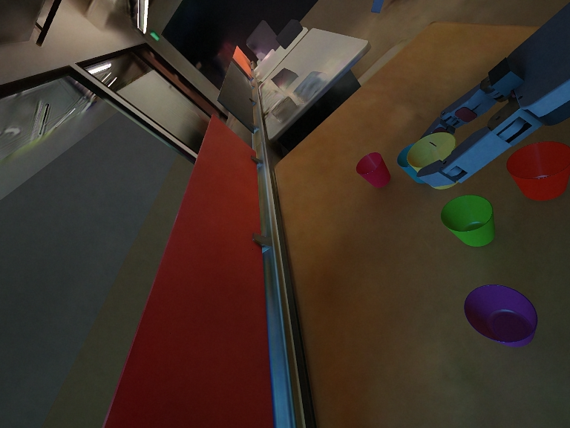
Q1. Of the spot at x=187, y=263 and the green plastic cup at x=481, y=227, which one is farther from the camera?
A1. the spot at x=187, y=263

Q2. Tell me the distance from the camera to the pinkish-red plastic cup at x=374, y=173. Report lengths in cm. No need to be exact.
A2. around 67 centimetres

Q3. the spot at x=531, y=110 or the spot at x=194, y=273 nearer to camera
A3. the spot at x=531, y=110

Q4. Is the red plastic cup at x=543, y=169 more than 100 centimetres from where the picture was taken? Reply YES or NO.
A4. NO

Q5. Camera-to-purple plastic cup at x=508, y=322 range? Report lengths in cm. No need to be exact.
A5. around 39 centimetres

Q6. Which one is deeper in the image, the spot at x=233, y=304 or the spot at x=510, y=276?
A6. the spot at x=233, y=304

